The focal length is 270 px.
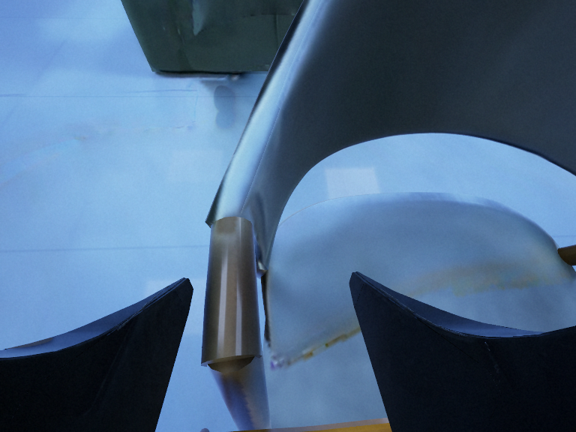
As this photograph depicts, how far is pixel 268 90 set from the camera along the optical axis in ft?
0.697

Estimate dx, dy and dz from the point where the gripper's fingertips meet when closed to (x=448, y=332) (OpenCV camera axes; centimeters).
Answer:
(5.0, 0.0, -7.2)

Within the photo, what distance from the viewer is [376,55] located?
11.03 inches

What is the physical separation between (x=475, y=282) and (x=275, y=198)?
0.303 meters

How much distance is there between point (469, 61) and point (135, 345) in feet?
1.312

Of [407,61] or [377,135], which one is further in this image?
[377,135]

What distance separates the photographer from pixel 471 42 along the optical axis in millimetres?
291

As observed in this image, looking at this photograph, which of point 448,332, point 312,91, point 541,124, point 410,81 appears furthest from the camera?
point 541,124

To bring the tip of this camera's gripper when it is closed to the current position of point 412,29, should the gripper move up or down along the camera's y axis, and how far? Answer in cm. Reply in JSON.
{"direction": "up", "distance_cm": 21.7}

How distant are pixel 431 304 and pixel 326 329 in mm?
142

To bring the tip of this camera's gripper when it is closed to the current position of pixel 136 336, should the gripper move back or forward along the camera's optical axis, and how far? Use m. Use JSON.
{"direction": "back", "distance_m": 0.049}

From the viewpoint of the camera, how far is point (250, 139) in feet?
0.642

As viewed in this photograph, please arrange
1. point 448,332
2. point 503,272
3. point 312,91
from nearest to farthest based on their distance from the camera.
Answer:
1. point 448,332
2. point 312,91
3. point 503,272

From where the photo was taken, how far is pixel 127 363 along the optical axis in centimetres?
8.6

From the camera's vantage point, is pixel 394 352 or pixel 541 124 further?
pixel 541 124

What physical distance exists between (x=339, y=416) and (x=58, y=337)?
0.306 m

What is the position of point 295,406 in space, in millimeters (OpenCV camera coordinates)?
(9, 208, 294)

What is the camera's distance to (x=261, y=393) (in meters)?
0.169

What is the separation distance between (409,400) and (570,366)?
62 millimetres

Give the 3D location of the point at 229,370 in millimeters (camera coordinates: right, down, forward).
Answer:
(-28, 74, 128)

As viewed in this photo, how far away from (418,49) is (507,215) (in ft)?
1.004

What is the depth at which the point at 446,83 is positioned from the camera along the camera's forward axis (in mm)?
324

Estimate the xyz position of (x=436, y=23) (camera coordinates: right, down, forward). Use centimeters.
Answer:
(15.0, -19.5, 27.3)

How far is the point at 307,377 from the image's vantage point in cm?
30.8

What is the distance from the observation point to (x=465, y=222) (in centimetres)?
41.5

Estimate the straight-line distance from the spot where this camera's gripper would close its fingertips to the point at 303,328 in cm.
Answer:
22.6

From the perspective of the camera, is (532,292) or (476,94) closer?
(476,94)
